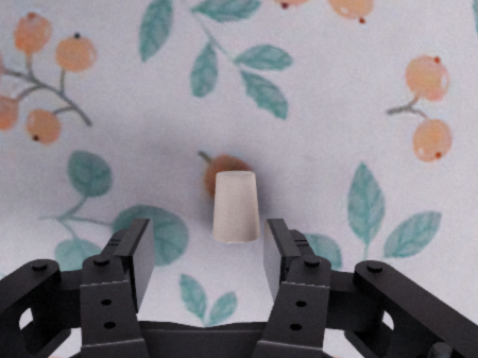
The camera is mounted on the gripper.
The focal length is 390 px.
the small white tapered cylinder long side (millimetres):
29
the small white tapered cylinder_width (millimetres):
18
estimated depth of the small white tapered cylinder (millimetres):
153
